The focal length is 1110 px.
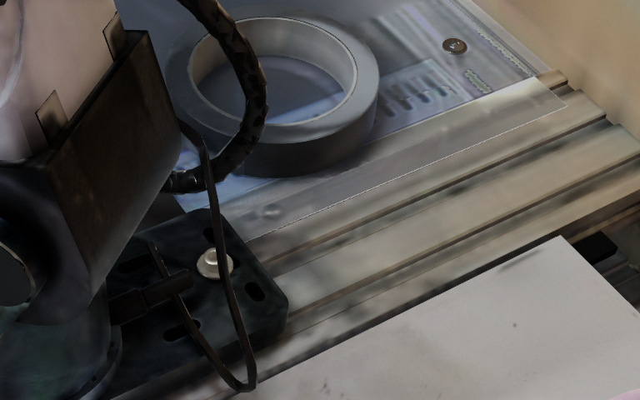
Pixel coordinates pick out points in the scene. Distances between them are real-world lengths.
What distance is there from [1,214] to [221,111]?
8.27 inches

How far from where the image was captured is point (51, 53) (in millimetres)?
298

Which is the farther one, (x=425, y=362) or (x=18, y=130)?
(x=425, y=362)

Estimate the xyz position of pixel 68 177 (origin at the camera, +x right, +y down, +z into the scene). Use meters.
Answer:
(-0.069, -0.006, 0.305)

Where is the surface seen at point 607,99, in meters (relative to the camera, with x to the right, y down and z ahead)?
(0.146, -0.051, 0.565)

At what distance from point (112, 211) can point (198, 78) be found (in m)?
0.240

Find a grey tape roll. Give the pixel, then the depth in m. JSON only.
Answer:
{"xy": [291, 148], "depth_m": 0.505}

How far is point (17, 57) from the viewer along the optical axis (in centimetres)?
28.7

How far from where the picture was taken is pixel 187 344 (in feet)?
1.428

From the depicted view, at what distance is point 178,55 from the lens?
53.8 cm

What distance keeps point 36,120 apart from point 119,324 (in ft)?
0.501

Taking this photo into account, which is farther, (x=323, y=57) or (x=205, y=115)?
(x=323, y=57)

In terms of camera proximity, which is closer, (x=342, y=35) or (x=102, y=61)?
(x=102, y=61)

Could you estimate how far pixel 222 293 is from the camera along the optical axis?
0.454m

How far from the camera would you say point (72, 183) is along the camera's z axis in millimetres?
306

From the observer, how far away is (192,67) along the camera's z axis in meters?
0.542

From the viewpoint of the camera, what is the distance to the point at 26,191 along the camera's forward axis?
0.302 m

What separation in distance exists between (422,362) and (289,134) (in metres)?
0.122
